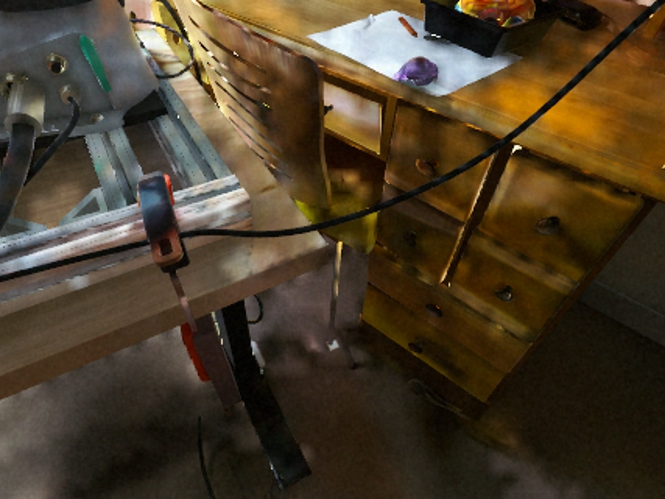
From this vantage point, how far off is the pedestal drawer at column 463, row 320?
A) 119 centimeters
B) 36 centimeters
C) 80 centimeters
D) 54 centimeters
C) 80 centimeters
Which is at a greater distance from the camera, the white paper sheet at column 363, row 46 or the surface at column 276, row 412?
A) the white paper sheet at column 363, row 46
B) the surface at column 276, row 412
B) the surface at column 276, row 412
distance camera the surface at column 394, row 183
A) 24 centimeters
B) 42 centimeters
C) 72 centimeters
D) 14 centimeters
C) 72 centimeters
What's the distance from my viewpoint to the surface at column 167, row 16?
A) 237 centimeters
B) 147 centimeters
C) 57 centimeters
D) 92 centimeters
D) 92 centimeters
